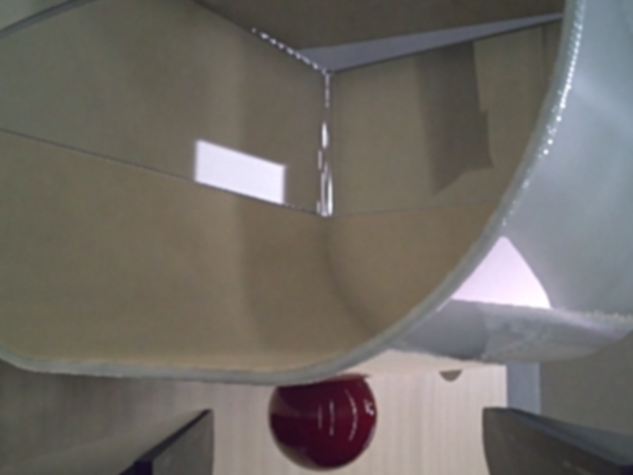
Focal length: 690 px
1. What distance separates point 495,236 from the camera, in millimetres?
74 millimetres
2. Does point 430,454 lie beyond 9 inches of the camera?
yes
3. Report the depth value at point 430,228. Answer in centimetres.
24.4 centimetres
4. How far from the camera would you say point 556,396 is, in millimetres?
1546 millimetres
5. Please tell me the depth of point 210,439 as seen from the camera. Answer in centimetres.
15.6 centimetres
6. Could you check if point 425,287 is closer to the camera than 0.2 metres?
no
